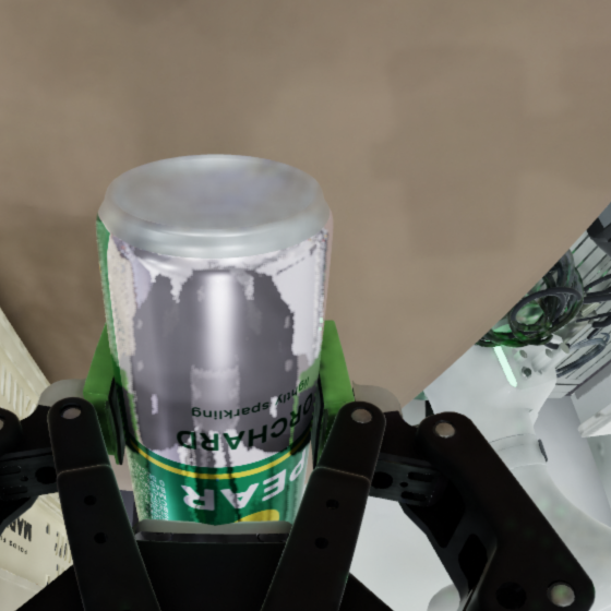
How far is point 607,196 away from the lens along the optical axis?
0.33m

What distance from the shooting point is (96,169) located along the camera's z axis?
0.833 feet

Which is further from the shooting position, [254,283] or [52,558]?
[52,558]

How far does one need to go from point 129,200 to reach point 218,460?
63mm

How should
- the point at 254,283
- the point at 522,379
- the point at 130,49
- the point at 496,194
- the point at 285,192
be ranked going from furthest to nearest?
the point at 522,379, the point at 496,194, the point at 130,49, the point at 285,192, the point at 254,283

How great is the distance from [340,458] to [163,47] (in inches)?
7.05

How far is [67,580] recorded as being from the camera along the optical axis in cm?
8.7

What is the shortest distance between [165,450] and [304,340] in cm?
4.2

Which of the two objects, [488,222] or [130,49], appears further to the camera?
[488,222]

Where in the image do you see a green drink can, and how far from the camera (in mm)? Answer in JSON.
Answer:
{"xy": [186, 265], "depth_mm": 99}

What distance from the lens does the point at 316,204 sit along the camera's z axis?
0.11 metres

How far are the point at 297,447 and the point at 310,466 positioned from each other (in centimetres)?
52.6

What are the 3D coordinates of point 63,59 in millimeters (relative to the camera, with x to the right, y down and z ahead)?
(-102, -102, 202)

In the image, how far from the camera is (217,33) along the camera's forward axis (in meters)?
0.21

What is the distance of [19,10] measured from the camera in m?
0.18

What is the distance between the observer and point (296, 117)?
0.815ft

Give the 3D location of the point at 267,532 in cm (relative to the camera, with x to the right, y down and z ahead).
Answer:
(-0.6, 4.5, 10.3)

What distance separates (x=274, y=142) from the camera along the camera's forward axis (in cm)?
25.9
